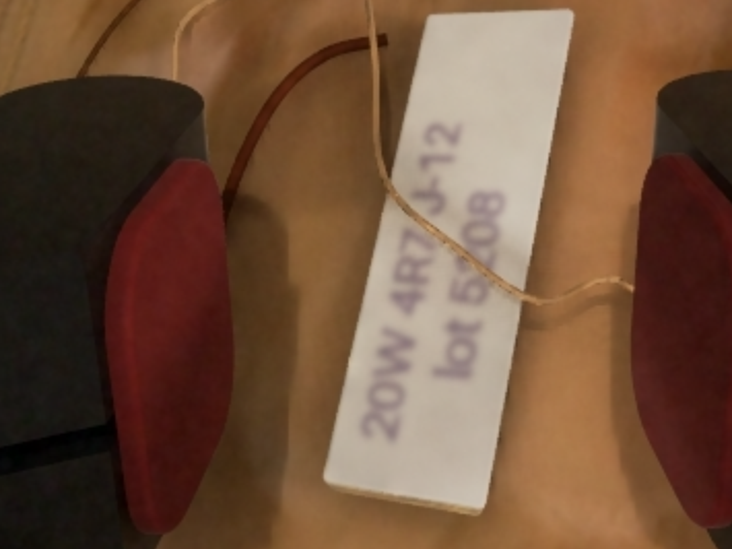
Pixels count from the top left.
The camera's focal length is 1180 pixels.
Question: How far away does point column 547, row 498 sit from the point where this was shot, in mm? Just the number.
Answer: 174

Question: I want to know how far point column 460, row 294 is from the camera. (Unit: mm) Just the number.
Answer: 169

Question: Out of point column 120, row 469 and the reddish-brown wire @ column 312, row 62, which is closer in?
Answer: point column 120, row 469

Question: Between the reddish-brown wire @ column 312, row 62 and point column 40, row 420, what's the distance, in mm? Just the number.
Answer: 101

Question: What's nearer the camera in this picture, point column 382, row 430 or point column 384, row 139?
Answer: point column 382, row 430

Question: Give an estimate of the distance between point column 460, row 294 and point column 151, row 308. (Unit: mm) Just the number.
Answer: 68

